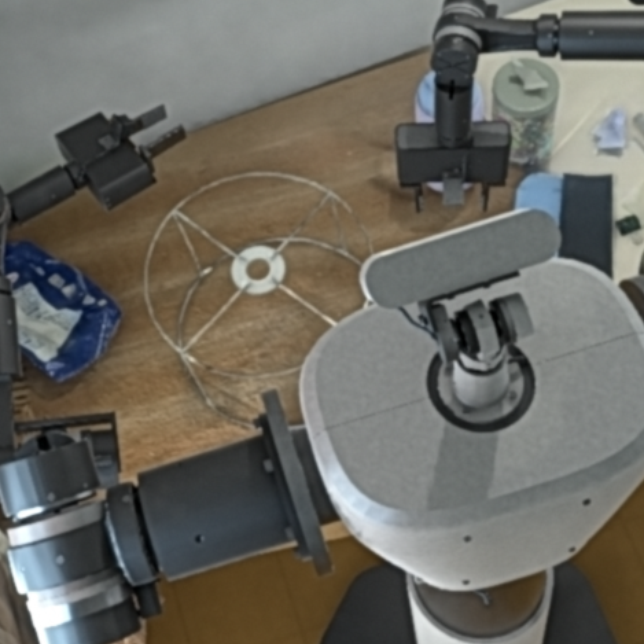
I'd like to know the distance between the surface at (x=199, y=319) and the surface at (x=571, y=512).
3.1 feet
The surface at (x=199, y=319) and the surface at (x=571, y=512): which of them is farther from the lens?
The surface at (x=199, y=319)
What's the range from the camera to the surface at (x=376, y=80)?
7.3 feet
The surface at (x=98, y=466) or the surface at (x=58, y=221): which one is farther away from the camera?
The surface at (x=58, y=221)
Depth ordering question: the surface at (x=287, y=353) in front of the surface at (x=530, y=471) relative to the camera?
No
dist the surface at (x=376, y=80) to the surface at (x=287, y=353)?
1.6 feet
